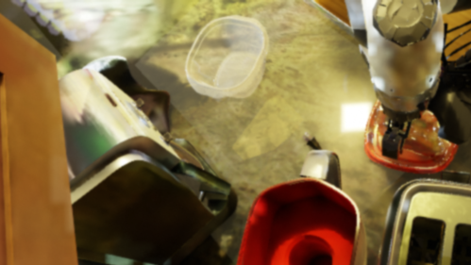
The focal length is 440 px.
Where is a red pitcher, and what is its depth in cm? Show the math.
Position in the image: (293, 227)
Opposite edges: (242, 237), (367, 254)
Span in pixels = √((367 − 242)² + (254 − 237)²) = 126 px
Physical span ≈ 16.3 cm
Depth = focal length × physical span / span in pixels = 440 × 16.3 / 126 = 56.9 cm
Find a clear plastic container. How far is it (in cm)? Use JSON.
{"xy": [231, 55], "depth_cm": 96.5}
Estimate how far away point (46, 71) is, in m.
0.36
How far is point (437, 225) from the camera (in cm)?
59.8
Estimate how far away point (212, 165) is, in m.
0.88
